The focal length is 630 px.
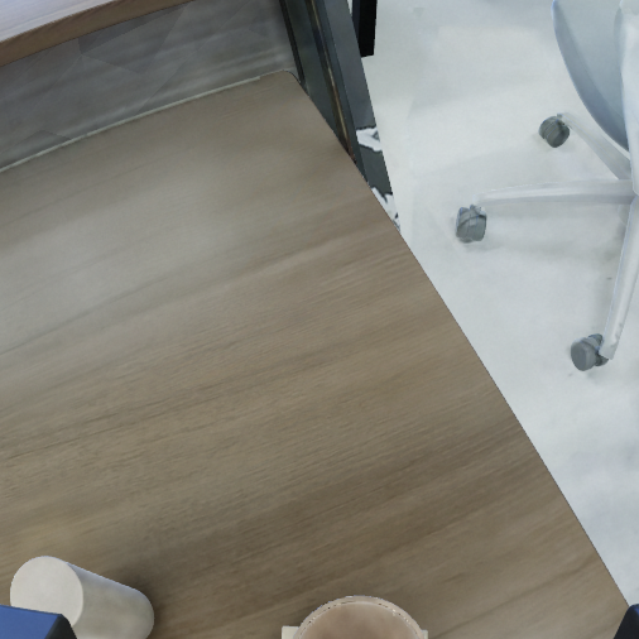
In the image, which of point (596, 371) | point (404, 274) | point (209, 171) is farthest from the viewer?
point (596, 371)

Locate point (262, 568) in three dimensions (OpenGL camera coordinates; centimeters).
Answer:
(-2.8, -11.8, -28.0)

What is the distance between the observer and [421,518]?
11.43 inches

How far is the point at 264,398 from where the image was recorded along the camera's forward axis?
324 mm

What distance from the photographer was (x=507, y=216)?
1.283m

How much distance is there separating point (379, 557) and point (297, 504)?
47 millimetres

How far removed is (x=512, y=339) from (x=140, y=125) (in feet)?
2.866

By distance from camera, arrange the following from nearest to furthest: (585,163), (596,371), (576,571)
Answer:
1. (576,571)
2. (596,371)
3. (585,163)

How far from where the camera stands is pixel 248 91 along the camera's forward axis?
0.448 meters

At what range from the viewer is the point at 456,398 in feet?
1.055

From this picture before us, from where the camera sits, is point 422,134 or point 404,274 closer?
point 404,274

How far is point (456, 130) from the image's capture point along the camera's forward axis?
1420 mm

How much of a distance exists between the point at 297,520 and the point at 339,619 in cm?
8.9

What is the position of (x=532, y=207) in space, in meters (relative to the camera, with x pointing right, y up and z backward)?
(0.462, 0.244, -1.296)

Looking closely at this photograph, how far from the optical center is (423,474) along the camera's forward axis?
0.302 metres

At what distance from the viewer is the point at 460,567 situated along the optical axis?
277 millimetres

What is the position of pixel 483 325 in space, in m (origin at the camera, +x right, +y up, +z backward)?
(0.307, -0.011, -1.149)

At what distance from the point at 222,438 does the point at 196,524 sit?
46 millimetres

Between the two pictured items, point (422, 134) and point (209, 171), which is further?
point (422, 134)

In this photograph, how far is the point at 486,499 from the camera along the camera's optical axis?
293 millimetres

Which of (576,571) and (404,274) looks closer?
(576,571)

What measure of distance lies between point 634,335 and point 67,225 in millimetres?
1086

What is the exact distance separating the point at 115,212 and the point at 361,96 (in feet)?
0.734
